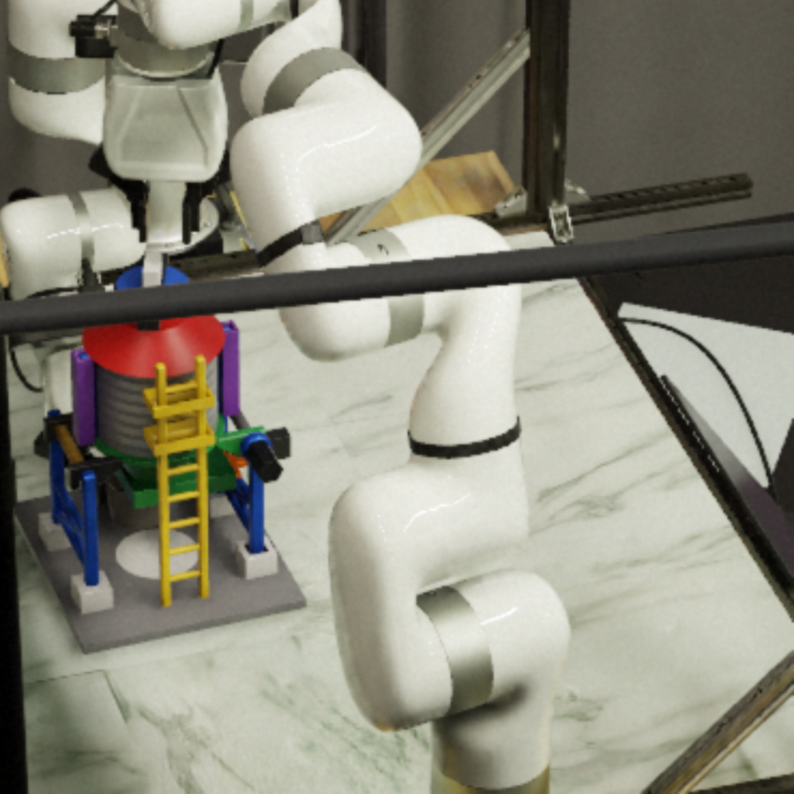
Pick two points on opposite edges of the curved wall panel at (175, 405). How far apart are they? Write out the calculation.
Physical size ≈ 11.3 cm
Edge pixels: (94, 413), (220, 402)
Size in pixels = √((220 - 94)² + (413 - 402)²) = 126 px
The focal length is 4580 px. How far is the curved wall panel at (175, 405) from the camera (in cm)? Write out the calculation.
Depth = focal length · physical size / size in pixels = 4580 · 11.3 / 126 = 410.7 cm
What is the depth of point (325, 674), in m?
4.041
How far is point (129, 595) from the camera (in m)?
4.124
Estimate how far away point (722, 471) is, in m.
4.275
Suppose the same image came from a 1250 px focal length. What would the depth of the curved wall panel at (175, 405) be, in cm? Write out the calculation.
Depth = focal length · physical size / size in pixels = 1250 · 11.3 / 126 = 112.1 cm
